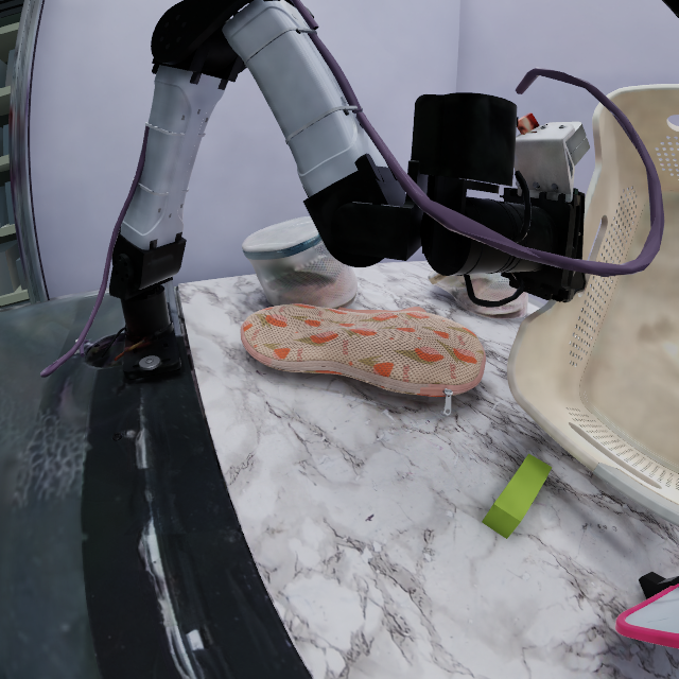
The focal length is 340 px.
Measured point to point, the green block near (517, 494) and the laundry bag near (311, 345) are 26.2 cm apart.
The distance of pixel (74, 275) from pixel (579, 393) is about 92.1 cm.
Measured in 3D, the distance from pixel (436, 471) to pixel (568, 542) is 13.9 cm.
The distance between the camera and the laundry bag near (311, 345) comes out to 38.7 cm.
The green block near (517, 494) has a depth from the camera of 22.7 cm.
